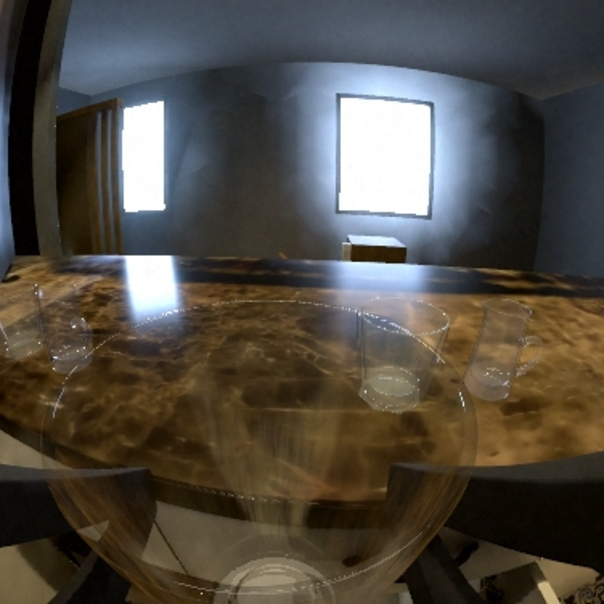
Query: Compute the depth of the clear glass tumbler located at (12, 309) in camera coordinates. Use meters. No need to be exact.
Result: Around 0.24 meters
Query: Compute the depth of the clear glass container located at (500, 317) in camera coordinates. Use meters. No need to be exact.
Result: Around 0.23 meters
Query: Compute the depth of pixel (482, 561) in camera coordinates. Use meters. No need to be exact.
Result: Around 0.22 meters
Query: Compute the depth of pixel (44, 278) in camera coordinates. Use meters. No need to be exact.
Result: Around 0.57 meters
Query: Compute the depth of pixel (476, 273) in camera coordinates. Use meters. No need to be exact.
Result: Around 0.69 meters
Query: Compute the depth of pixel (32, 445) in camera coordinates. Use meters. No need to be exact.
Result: Around 0.19 meters
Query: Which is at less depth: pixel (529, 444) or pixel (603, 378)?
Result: Pixel (529, 444)
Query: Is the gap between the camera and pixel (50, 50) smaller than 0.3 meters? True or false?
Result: False
